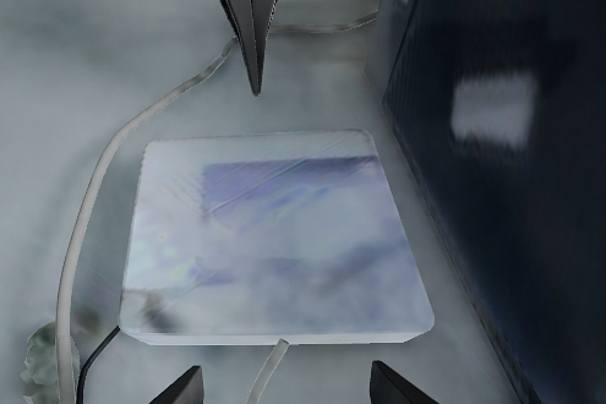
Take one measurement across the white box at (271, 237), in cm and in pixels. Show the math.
Real size ≈ 13.8 cm
Edges: (128, 240), (405, 235)
Size in pixels = √((405 − 128)² + (240 − 235)²) = 277 px
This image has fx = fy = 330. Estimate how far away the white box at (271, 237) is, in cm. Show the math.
Distance = focal length × real size / size in pixels = 330 × 13.8 / 277 = 16.4 cm
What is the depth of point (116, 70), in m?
0.277
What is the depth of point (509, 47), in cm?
13.1
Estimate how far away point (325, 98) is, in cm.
26.6
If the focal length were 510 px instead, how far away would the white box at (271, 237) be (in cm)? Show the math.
Distance = focal length × real size / size in pixels = 510 × 13.8 / 277 = 25.4 cm
